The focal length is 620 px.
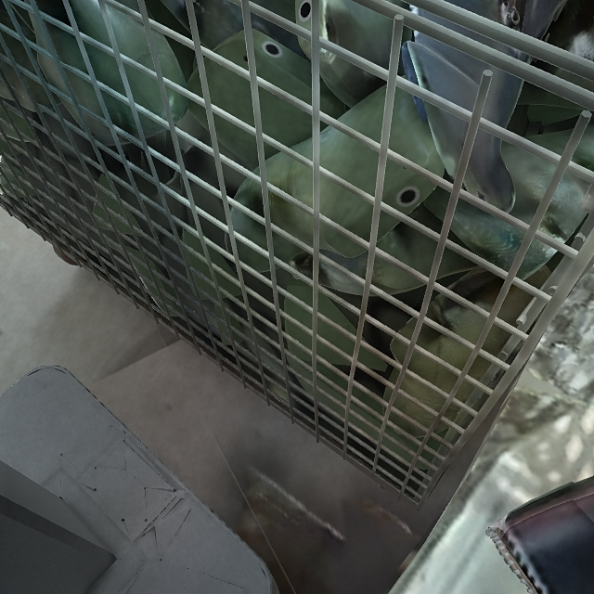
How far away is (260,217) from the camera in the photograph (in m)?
0.531

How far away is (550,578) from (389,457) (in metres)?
0.609

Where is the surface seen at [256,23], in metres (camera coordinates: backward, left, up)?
(-0.586, 0.038, 0.260)

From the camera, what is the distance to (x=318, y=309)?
2.360ft

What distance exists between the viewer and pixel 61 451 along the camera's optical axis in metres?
0.879

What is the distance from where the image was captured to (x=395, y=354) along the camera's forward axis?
59.0 centimetres

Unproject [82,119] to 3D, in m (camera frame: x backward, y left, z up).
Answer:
(-0.611, 0.213, 0.176)

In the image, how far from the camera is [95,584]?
2.599ft

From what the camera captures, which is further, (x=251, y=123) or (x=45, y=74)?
(x=45, y=74)

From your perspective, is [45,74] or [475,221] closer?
[475,221]

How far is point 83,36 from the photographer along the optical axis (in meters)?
0.500

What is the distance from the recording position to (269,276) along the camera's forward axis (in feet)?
2.521

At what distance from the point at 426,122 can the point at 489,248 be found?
0.124 metres

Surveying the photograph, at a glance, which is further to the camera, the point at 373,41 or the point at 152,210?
the point at 152,210

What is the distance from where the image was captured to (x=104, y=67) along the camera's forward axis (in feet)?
1.789

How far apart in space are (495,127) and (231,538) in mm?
673

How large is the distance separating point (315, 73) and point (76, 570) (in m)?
0.639
